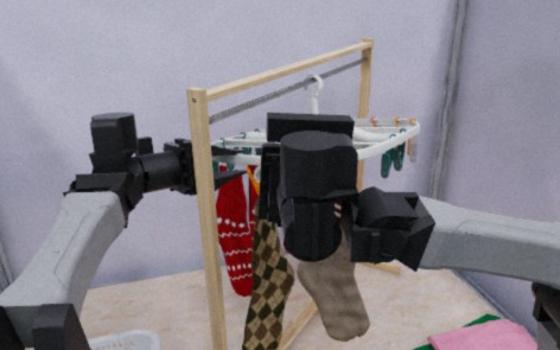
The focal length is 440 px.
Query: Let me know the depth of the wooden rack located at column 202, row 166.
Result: I'd say 57.7 cm.
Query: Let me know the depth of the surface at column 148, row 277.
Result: I'd say 121.1 cm.
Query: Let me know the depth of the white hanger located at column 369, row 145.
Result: I'd say 68.7 cm.
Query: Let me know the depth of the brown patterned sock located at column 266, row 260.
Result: I'd say 72.1 cm.
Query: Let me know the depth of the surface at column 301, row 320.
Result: I'd say 100.2 cm.
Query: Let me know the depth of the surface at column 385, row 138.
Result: I'd say 74.2 cm.
